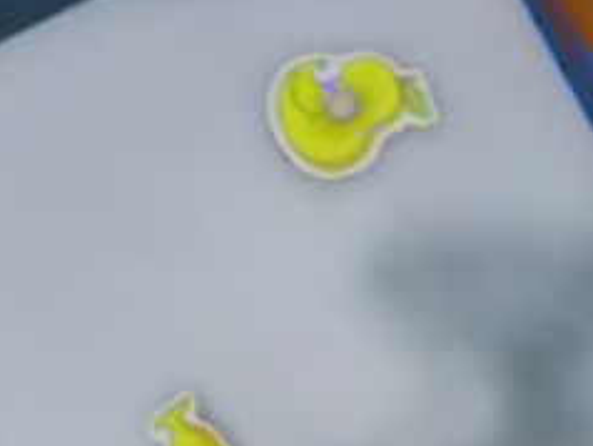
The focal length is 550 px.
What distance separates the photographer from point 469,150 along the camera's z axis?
9.07 inches

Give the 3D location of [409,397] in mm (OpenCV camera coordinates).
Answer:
(42, 67, 209)

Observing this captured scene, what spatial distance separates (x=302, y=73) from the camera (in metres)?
0.22

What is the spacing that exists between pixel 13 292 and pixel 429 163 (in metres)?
0.17

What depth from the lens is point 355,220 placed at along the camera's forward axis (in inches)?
8.60

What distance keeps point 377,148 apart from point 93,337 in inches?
5.04

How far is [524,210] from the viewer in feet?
0.75

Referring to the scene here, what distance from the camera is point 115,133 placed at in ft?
0.69

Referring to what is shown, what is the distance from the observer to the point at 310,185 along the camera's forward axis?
0.22m

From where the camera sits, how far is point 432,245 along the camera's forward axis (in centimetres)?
22.1

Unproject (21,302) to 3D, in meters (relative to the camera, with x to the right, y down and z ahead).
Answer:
(-0.102, 0.029, 0.193)

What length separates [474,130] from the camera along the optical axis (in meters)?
0.23

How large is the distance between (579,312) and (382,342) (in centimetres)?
7.8

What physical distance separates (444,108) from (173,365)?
14.3cm

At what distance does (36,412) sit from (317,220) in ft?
0.42

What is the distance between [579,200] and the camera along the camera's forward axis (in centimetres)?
23.3

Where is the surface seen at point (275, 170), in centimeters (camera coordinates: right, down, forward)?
(-0.9, -1.9, 21.7)
